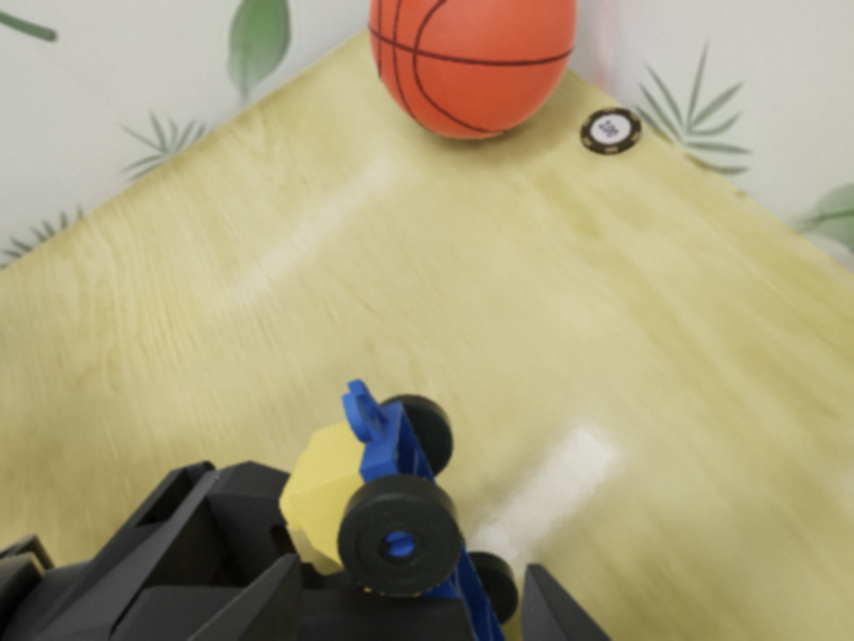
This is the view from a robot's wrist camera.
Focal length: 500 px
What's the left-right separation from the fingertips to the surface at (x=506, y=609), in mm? Right 29 mm.
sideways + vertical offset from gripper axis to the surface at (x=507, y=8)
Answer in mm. Right 43 mm / up 161 mm.
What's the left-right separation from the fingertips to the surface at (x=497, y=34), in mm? Right 38 mm.
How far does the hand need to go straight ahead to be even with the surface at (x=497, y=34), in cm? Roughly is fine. 22 cm.
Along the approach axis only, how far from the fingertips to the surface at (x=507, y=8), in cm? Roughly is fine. 22 cm.
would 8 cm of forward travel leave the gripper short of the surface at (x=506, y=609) No.
